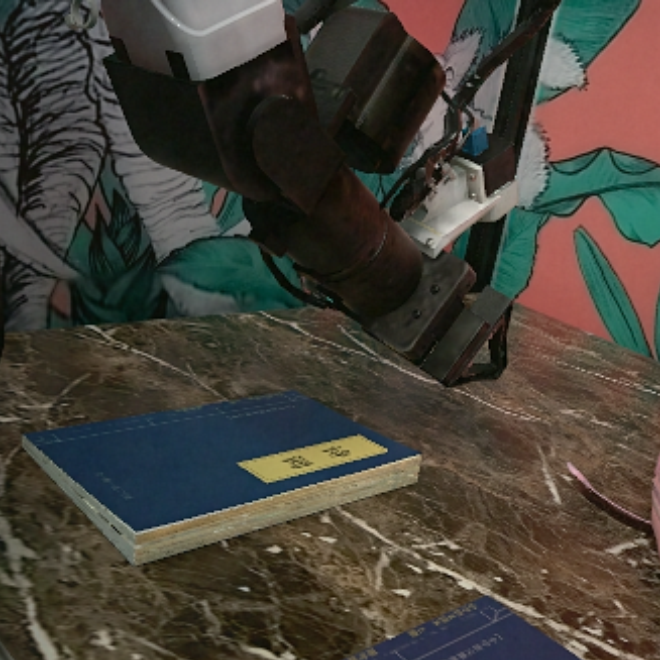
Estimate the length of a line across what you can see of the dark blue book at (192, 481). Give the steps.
True size ≈ 19.2 cm
Endpoints: (72, 501), (407, 447)
Apparent size = sqrt((407 - 72)^2 + (501 - 447)^2) = 339 px
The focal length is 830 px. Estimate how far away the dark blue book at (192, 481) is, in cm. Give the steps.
Depth = focal length * true size / apparent size = 830 * 19.2 / 339 = 47.0 cm
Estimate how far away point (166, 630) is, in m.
0.350
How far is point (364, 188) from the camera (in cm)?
44.2
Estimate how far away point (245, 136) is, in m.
0.350
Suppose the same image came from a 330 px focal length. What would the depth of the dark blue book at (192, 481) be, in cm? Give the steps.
Depth = focal length * true size / apparent size = 330 * 19.2 / 339 = 18.7 cm
